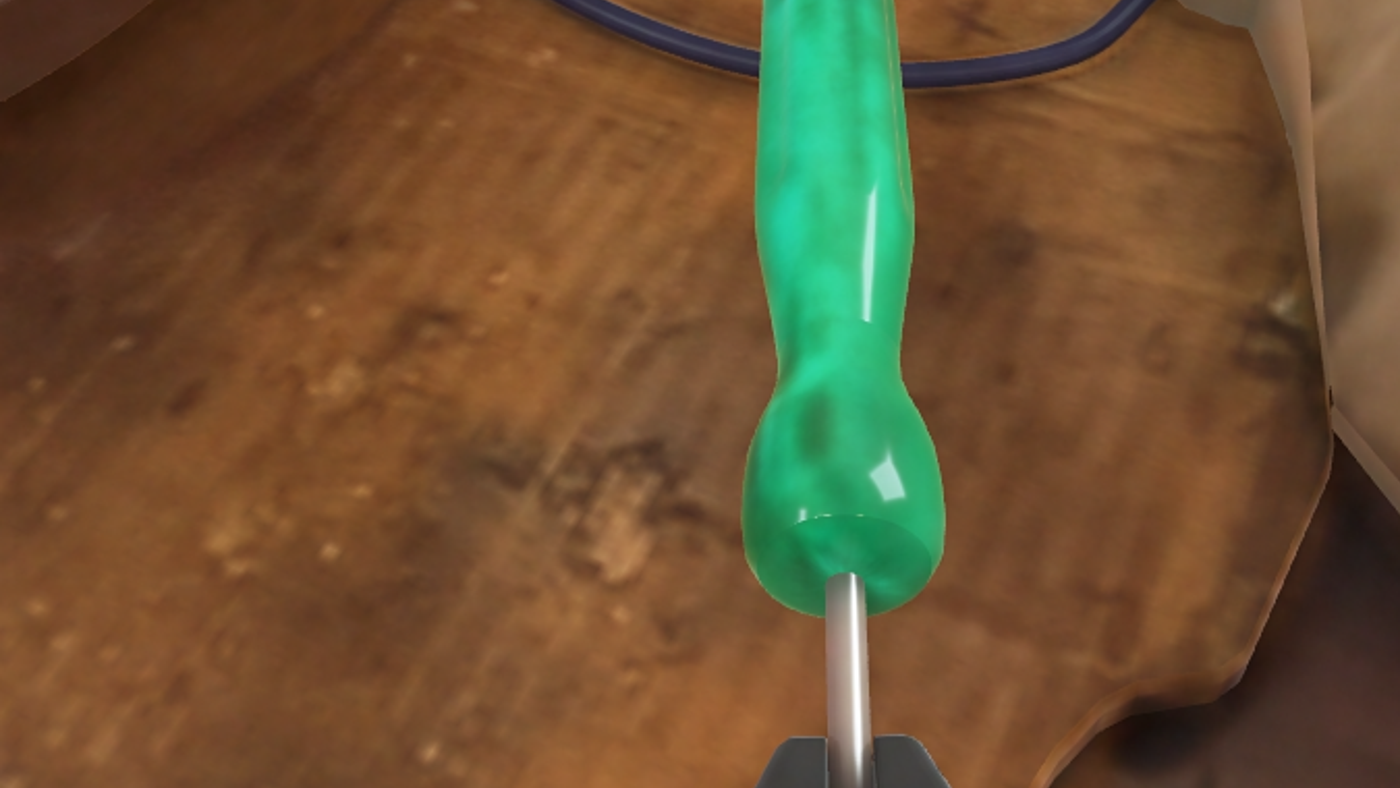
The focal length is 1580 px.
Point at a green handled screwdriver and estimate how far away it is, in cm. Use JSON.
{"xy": [849, 214], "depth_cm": 14.1}
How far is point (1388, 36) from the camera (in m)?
0.178
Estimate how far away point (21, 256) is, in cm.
21.3
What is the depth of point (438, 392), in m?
0.197
